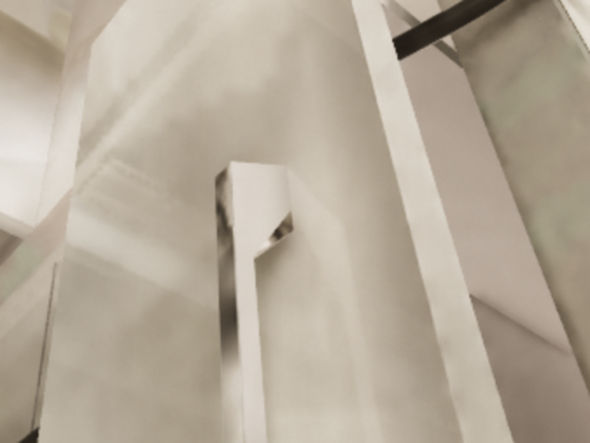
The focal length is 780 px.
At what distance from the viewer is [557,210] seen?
236mm

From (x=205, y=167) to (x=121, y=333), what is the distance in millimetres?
68

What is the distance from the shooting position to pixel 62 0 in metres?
0.834

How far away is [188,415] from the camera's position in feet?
0.727

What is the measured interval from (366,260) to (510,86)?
0.112 m

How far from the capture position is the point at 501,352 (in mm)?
538

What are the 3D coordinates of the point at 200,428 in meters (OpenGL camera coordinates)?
(-0.026, -0.058, -0.215)

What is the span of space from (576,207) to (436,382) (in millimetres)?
95

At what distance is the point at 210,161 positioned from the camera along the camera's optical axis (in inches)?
11.09

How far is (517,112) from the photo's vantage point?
266 millimetres

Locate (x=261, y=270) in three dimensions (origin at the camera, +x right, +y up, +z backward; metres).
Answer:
(-0.010, -0.014, -0.226)

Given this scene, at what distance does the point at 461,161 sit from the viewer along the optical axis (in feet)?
1.526

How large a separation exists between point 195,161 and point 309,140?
6.8 centimetres

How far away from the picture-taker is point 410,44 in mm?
280

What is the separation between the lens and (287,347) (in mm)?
201

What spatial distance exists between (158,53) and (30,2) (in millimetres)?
486

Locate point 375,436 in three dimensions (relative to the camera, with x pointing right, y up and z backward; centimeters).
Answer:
(1.7, -4.6, -16.6)
